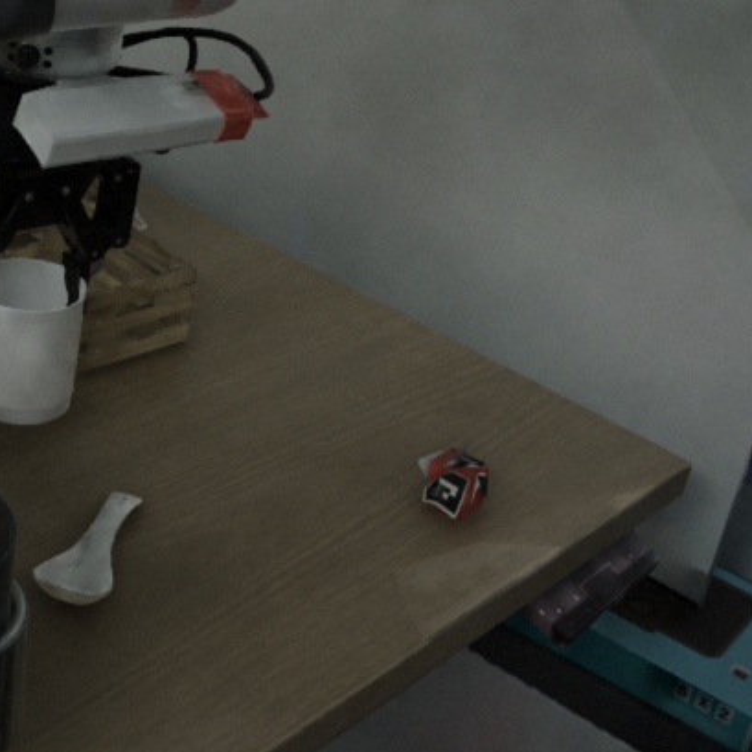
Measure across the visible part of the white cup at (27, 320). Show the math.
Real size ≈ 10.7 cm
Opposite edges: (12, 424), (36, 259)
Size in pixels = √((36 - 12)² + (424 - 259)²) = 167 px
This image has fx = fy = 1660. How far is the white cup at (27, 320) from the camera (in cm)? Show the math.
Depth = focal length × real size / size in pixels = 1660 × 10.7 / 167 = 106.4 cm
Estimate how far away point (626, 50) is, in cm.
118.2
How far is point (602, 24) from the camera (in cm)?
118.9
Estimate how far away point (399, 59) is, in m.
1.32
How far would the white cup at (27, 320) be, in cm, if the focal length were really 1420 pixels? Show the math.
Depth = focal length × real size / size in pixels = 1420 × 10.7 / 167 = 91.0 cm
